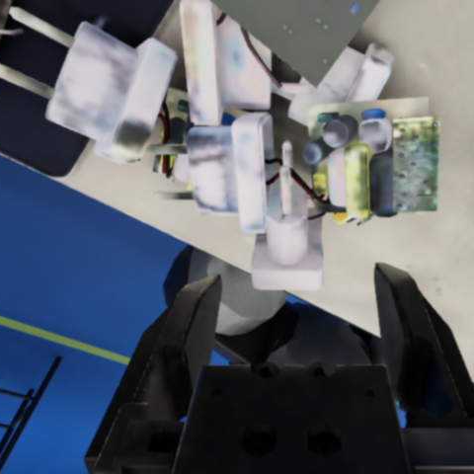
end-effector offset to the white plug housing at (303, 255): right: 0.1 inches, up: 0.1 inches, forward: 0.2 inches
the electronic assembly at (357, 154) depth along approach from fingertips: 0.4 inches
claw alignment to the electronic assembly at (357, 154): right: 0.8 inches, up: 1.6 inches
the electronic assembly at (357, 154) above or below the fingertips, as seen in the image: above
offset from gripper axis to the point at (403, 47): right: 1.7 inches, up: 2.8 inches
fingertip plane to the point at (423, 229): 3.4 inches
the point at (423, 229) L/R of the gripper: right
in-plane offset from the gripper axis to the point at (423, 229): right: 2.9 inches, down: 1.2 inches
